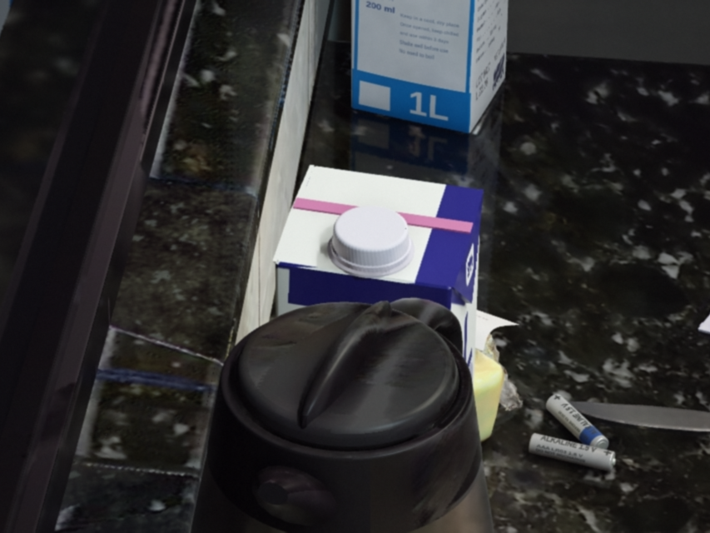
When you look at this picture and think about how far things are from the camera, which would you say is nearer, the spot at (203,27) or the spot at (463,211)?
The spot at (463,211) sits closer.
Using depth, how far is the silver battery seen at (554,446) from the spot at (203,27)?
I get 0.30 metres.
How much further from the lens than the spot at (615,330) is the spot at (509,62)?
Close to 0.23 metres.
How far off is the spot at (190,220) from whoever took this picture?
Its depth is about 1.37 metres.
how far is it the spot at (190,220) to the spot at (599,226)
I get 0.33 metres.
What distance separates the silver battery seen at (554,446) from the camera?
About 1.42 metres from the camera.
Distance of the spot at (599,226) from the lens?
Somewhere near 1.61 metres.
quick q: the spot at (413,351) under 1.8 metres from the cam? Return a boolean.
true
